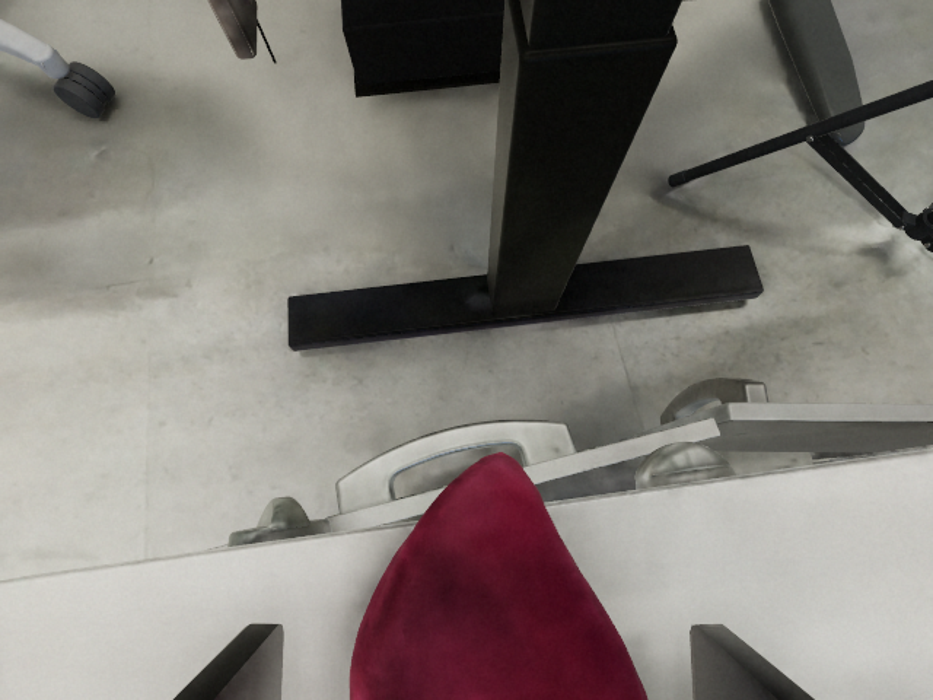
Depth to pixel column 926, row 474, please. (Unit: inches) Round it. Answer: ~5 inches.
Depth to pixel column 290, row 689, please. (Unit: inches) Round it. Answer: ~4 inches.
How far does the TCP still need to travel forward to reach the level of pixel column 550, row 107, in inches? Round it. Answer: ~5 inches.
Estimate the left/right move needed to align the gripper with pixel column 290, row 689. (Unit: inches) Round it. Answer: Left: 2 inches.
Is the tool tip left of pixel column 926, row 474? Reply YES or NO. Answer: YES.
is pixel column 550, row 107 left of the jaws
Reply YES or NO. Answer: NO.
